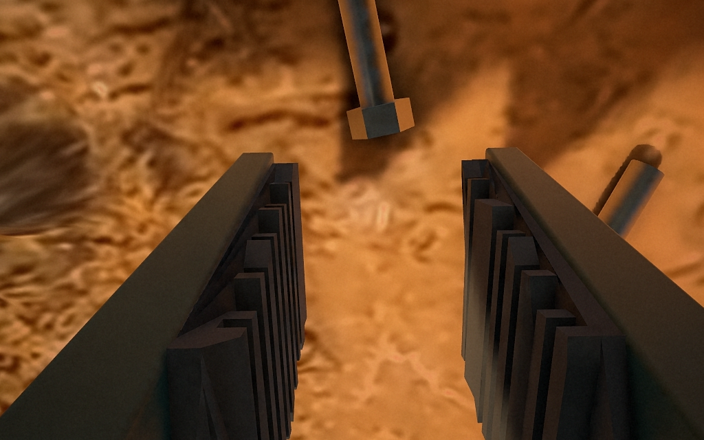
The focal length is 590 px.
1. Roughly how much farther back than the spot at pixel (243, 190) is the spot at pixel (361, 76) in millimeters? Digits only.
38
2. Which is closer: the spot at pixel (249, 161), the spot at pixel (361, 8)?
spot at pixel (249, 161)
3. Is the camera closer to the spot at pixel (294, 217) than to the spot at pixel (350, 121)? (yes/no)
Yes
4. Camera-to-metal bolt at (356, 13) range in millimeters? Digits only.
96
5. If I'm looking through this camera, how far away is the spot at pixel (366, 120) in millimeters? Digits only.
99
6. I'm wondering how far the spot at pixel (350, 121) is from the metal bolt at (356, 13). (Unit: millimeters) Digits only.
18
